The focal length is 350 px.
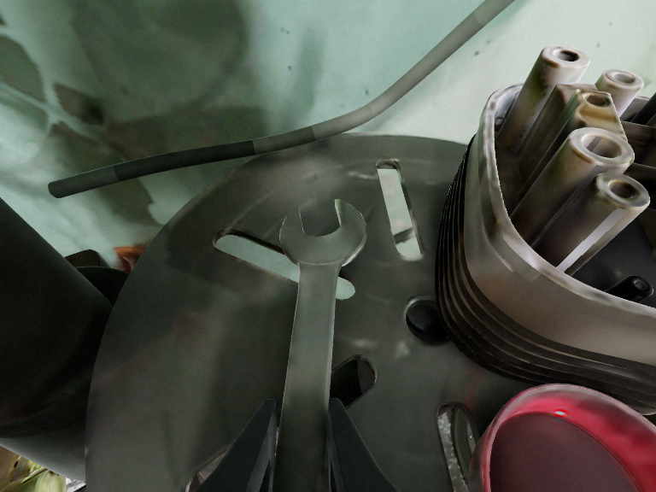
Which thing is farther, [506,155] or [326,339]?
[506,155]

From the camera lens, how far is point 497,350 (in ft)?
0.426

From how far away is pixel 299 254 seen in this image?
133mm

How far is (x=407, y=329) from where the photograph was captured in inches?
6.00

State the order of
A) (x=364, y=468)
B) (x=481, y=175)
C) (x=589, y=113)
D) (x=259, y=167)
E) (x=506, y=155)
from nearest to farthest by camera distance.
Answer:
(x=364, y=468)
(x=589, y=113)
(x=481, y=175)
(x=506, y=155)
(x=259, y=167)

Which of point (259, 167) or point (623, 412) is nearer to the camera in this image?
point (623, 412)

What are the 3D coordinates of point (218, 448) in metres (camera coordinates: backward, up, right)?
(-0.122, -0.072, -0.039)

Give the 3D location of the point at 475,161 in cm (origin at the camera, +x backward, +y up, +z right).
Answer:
(-14.1, 3.5, 6.0)

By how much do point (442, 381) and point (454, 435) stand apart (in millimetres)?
565

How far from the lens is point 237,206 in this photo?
0.191m

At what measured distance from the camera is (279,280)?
164mm

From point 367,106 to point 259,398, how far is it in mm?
162

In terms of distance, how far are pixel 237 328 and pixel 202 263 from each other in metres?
0.039

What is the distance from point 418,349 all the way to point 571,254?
0.072m

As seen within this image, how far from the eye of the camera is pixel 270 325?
150 millimetres

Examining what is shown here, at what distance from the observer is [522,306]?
0.108 metres

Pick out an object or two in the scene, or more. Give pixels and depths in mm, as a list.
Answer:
- grey metal wrench [319, 260]: 130 mm
- cord [491, 9]: 158 mm

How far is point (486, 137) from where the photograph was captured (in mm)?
129
